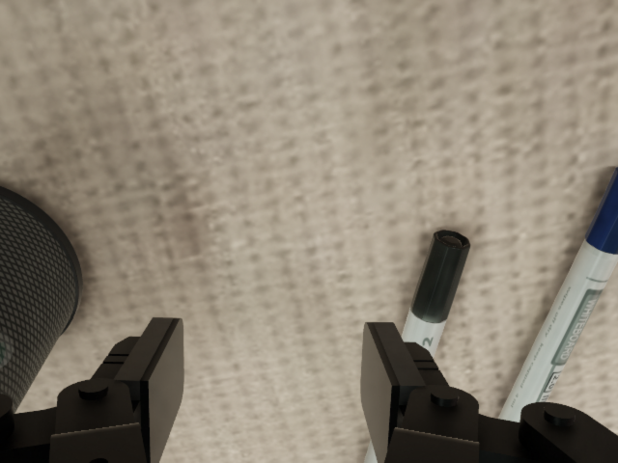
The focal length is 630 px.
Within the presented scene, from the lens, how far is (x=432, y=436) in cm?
9.0

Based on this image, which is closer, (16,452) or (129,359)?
(16,452)

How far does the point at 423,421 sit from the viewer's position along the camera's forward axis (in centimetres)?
10.4

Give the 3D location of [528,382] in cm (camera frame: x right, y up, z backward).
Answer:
(9.6, -6.6, -27.5)

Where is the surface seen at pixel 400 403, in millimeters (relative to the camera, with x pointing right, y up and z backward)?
(17, -33, -119)

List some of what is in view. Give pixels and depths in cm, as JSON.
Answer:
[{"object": "blue capped pen", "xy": [587, 286], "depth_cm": 24.9}]

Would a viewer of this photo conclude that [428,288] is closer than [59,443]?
No

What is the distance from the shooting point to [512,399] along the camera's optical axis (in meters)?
0.284

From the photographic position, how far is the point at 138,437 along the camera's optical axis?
0.285 feet

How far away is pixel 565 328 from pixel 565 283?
1.9cm

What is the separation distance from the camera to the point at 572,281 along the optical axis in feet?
0.828

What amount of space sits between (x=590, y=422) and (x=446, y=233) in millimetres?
148

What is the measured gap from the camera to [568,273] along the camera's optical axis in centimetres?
25.7

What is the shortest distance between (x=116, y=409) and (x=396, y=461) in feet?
0.158

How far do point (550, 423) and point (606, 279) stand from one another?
6.41 inches

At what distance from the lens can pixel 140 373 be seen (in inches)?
4.70

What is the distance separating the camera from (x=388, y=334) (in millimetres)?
144
